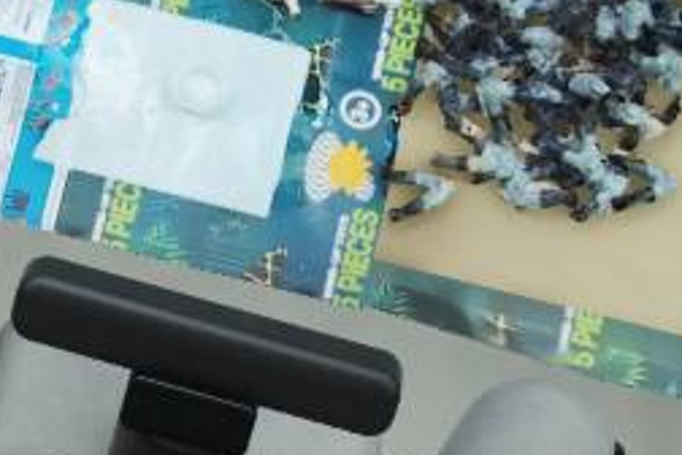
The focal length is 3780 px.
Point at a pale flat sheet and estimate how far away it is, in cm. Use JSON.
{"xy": [125, 93], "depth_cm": 231.4}
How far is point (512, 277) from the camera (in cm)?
227.4
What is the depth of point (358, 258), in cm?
227.2
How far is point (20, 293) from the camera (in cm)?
171.6
